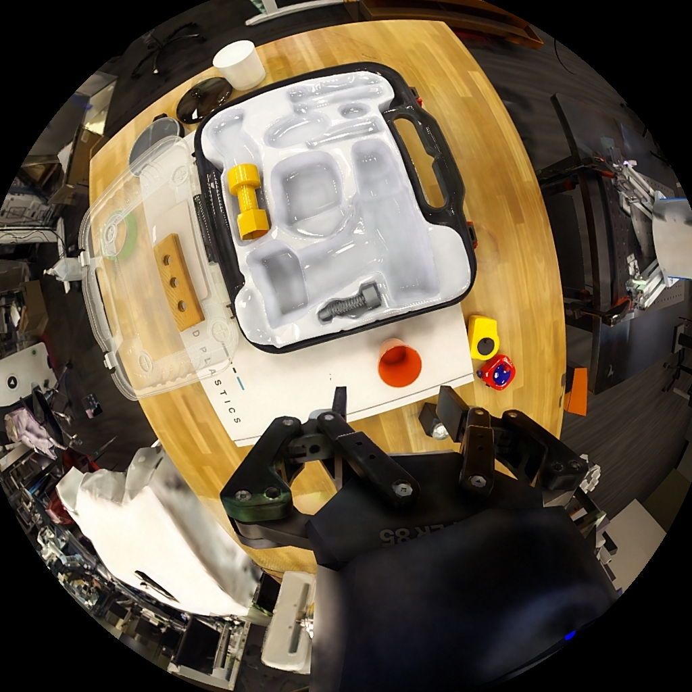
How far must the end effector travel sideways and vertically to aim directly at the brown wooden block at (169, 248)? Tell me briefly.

About 23.6 cm left and 12.7 cm up.

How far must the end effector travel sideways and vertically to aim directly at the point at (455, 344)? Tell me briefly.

About 9.0 cm right and 0.9 cm up.

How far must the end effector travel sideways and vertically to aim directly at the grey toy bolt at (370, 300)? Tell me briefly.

About 1.2 cm left and 6.0 cm up.

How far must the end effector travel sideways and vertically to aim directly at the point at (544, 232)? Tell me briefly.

About 31.7 cm right and 18.9 cm up.

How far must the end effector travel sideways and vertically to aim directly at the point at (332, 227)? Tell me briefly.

About 4.4 cm left and 12.4 cm up.

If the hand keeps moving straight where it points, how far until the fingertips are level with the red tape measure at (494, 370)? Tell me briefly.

About 19.4 cm.

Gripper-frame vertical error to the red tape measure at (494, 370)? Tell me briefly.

Move 5.6 cm down.

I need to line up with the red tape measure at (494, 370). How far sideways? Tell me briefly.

Best guess: 20.8 cm right.

